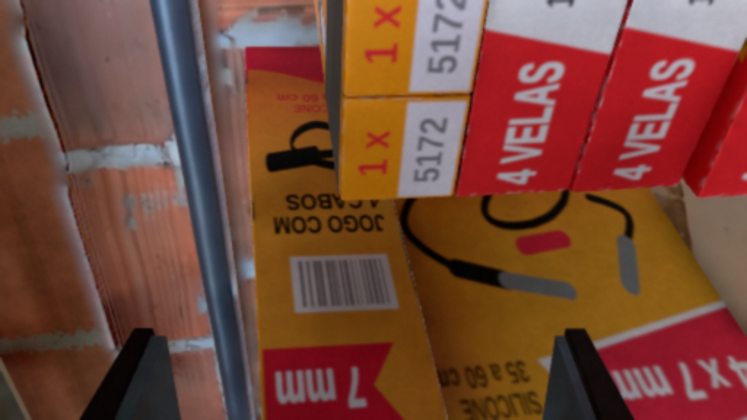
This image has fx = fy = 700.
[request] Give the distance from the end effector fingertips to the surface at (425, 340). I need it in mm.
[reply] 66 millimeters
[request] How much should the claw move across and up or down to aim at the surface at (645, 169)? I need it in mm.
[reply] 59 millimeters to the right / 47 millimeters up
[request] Along the tool's pointing axis, how far past the tip is the surface at (645, 169)? I need it in mm.
[reply] 12 millimeters
[request] By how much should the gripper move forward to bring its tips level with the surface at (308, 215)? I need it in mm.
[reply] 103 millimeters
